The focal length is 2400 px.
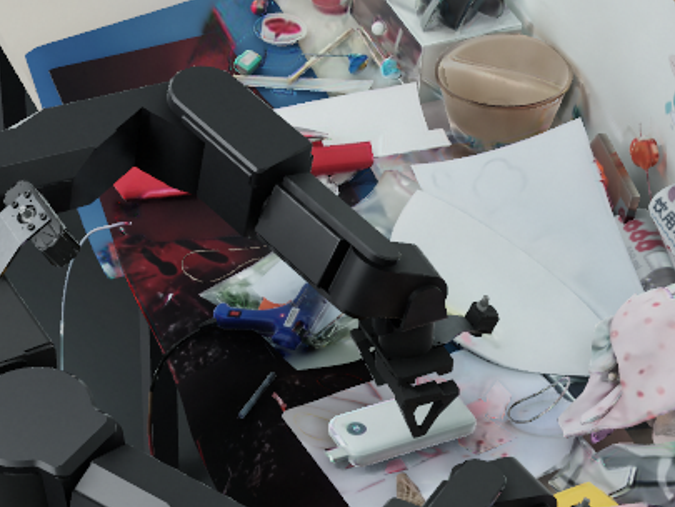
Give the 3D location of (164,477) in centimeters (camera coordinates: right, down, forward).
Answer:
(-14.9, 19.3, 206.3)

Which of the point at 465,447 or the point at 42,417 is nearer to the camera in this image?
the point at 42,417

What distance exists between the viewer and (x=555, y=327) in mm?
2754

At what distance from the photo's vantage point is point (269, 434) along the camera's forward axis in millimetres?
2617

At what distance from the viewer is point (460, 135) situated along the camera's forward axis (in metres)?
3.060

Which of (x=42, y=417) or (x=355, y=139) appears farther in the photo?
(x=355, y=139)

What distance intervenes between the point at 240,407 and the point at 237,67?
2.106ft

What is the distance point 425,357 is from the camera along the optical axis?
2.504 metres

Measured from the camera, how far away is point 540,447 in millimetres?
2602

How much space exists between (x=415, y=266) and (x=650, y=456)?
1.132 feet

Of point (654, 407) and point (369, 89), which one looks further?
point (369, 89)

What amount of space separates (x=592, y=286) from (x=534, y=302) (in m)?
0.080

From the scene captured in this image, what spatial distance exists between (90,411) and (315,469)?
523 mm

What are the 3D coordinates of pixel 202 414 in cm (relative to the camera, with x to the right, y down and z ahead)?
(-15.1, 18.0, 269.0)

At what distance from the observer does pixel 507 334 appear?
2.741m

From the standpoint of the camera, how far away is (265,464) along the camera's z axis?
2.597 meters

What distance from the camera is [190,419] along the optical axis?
8.867ft
